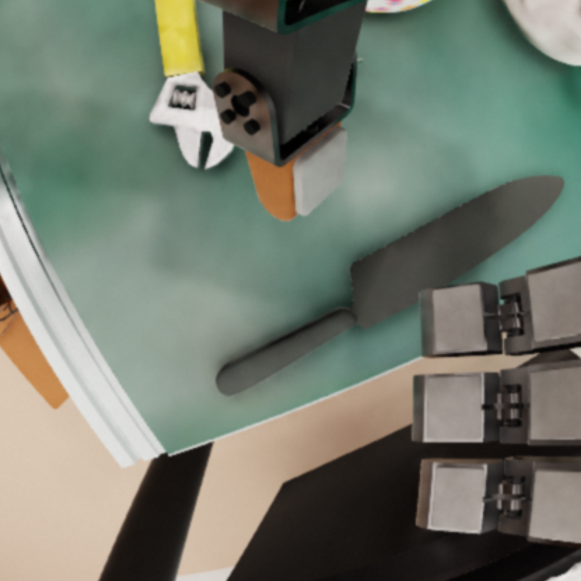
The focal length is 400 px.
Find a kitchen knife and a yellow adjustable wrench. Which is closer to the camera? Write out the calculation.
Kitchen knife: at (480, 227), depth ≈ 22.5 cm
Yellow adjustable wrench: at (179, 42), depth ≈ 18.4 cm
Comparison: 18.4 < 22.5
Answer: yellow adjustable wrench
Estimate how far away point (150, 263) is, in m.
0.235
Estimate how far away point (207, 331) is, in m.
0.250
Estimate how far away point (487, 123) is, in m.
0.210
